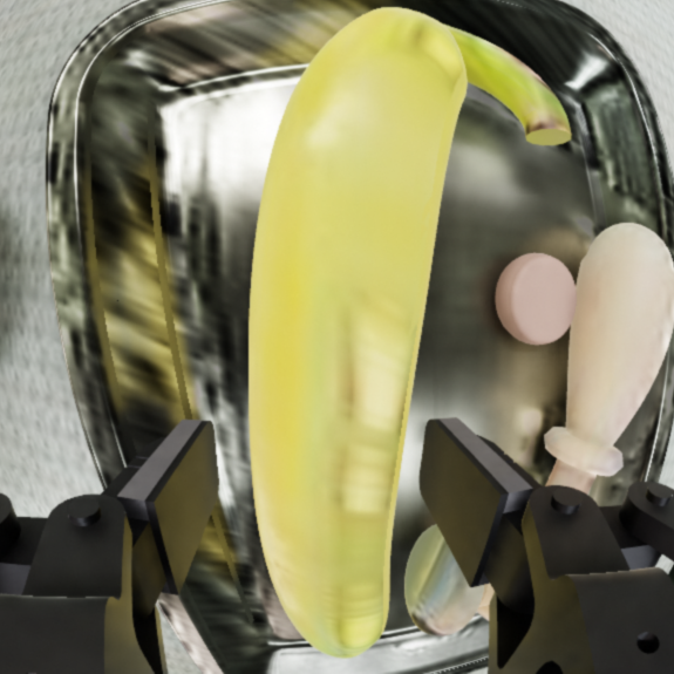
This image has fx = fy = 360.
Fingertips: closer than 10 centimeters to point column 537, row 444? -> Yes
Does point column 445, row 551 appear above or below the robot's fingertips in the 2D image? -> Below
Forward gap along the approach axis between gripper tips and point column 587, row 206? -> About 1.5 centimeters
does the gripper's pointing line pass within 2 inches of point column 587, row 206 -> No
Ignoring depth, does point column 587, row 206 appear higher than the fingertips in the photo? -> Yes
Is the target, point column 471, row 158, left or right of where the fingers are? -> Right
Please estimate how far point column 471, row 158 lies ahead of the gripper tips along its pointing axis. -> About 1.5 centimeters
